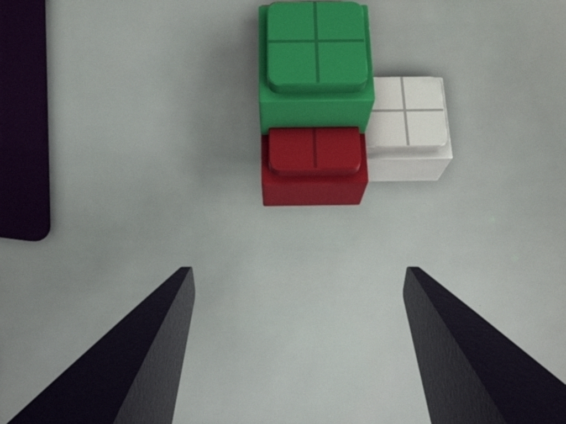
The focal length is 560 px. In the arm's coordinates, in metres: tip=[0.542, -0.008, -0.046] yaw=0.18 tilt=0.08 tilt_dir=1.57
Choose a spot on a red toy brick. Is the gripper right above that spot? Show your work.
Red toy brick: at (318, 178)
Going straight down, the gripper lands at: (294, 197)
Gap right in the image ~ 0.007 m
Gap up in the image ~ 0.010 m
Image right, in the arm's axes = (cos(yaw), sin(yaw)) = (cos(0.18), sin(0.18)) = (0.984, 0.179)
Image up, in the arm's axes = (-sin(yaw), cos(yaw)) = (-0.179, 0.984)
Move = gap right * image right + gap up * image up = 0.007 * (0.984, 0.179) + 0.010 * (-0.179, 0.984) = (0.005, 0.011) m
Goal = tip + move = (0.542, -0.008) + (0.005, 0.011) = (0.547, 0.003) m
Distance to move = sqrt(0.005**2 + 0.011**2) = 0.012 m
Lined up (within 0.02 m)? 0.012 < 0.02, so yes
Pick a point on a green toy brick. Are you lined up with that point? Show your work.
Green toy brick: at (307, 88)
Going straight down, the gripper lands at: (294, 197)
Gap right in the image ~ 0.003 m
Gap up in the image ~ 0.038 m
Image right, in the arm's axes = (cos(yaw), sin(yaw)) = (cos(0.18), sin(0.18)) = (0.984, 0.179)
Image up, in the arm's axes = (-sin(yaw), cos(yaw)) = (-0.179, 0.984)
Move = gap right * image right + gap up * image up = 0.003 * (0.984, 0.179) + 0.038 * (-0.179, 0.984) = (-0.004, 0.038) m
Goal = tip + move = (0.542, -0.008) + (-0.004, 0.038) = (0.538, 0.030) m
Distance to move = sqrt((-0.004)**2 + 0.038**2) = 0.038 m
Lined up (within 0.02 m)? 0.038 >= 0.02, so no
